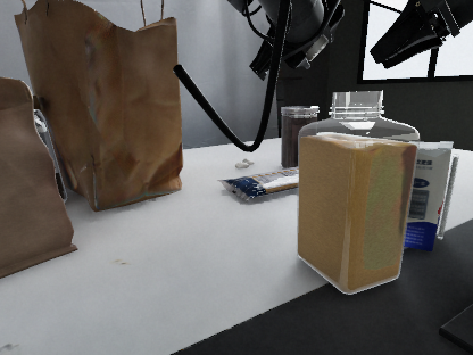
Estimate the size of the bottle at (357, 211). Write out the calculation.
Physical size ≈ 14.8 cm
Edge pixels: (356, 292), (360, 92)
Apparent size = √((360 - 356)² + (292 - 92)²) = 200 px
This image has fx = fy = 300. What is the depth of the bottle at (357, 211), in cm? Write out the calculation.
Distance = focal length · physical size / apparent size = 300 · 14.8 / 200 = 22.2 cm
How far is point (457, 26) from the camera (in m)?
0.361
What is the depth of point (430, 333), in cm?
20.2
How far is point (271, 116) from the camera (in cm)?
115.6
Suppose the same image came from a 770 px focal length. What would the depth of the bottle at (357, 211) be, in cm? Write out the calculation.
Distance = focal length · physical size / apparent size = 770 · 14.8 / 200 = 57.0 cm
